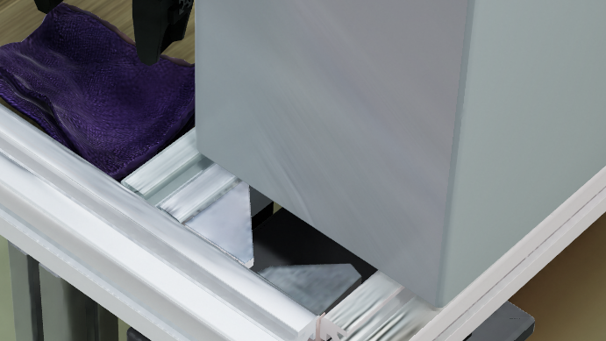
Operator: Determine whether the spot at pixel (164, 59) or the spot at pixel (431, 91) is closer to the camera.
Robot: The spot at pixel (431, 91).
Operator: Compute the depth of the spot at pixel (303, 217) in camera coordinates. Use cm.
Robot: 106 cm.
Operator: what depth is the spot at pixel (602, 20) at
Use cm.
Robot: 100 cm.
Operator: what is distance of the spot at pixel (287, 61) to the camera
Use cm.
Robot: 100 cm.
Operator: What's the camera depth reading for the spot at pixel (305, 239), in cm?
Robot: 111 cm.
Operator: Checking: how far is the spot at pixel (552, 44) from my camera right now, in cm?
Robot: 97 cm.
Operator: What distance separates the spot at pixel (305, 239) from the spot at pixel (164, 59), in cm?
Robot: 13 cm.
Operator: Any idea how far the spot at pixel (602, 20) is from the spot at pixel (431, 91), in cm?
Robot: 10 cm.
